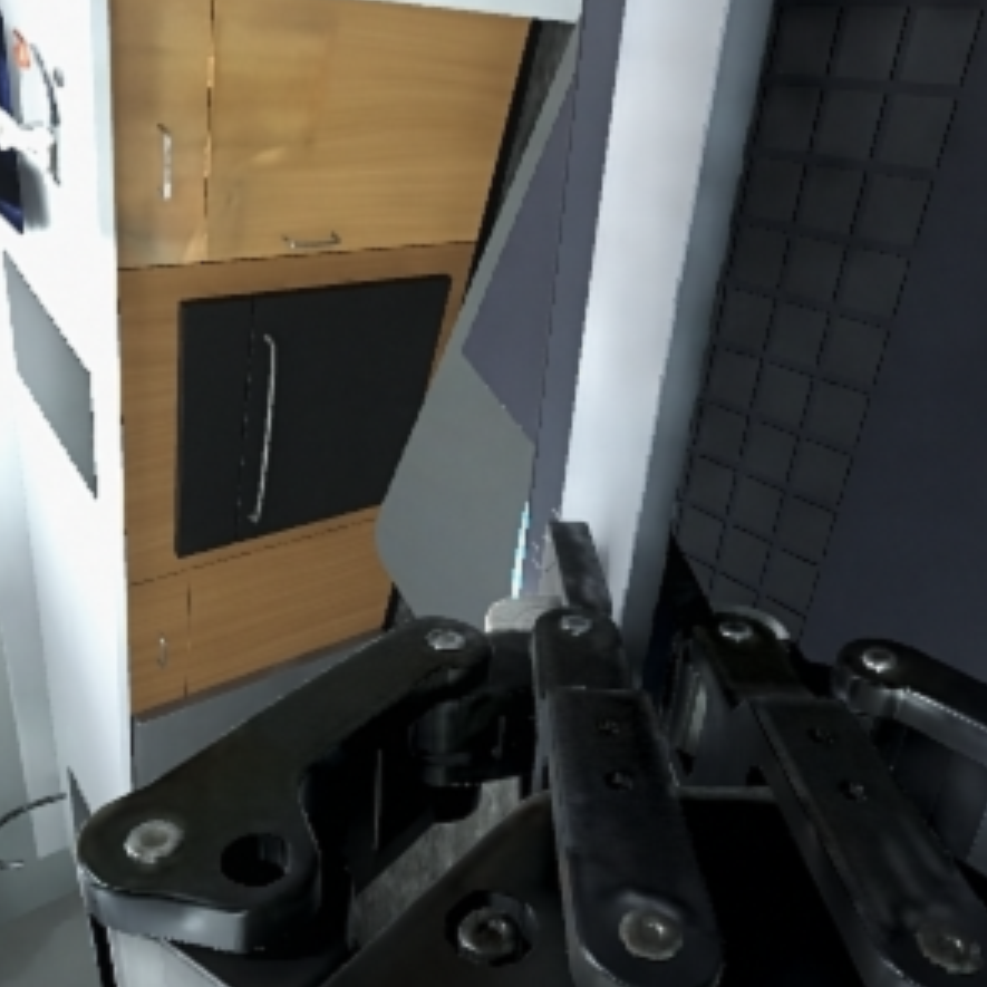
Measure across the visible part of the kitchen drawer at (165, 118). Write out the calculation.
True size ≈ 14.4 cm
Opposite edges: (110, 118), (207, 118)
Apparent size = 207 − 110 = 97 px
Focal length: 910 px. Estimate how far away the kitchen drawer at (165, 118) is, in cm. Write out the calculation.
Depth = focal length × true size / apparent size = 910 × 14.4 / 97 = 135.1 cm
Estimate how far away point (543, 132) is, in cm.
51.6
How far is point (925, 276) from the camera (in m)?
0.24
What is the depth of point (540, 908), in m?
0.09
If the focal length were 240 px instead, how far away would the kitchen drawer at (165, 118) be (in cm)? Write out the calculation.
Depth = focal length × true size / apparent size = 240 × 14.4 / 97 = 35.6 cm
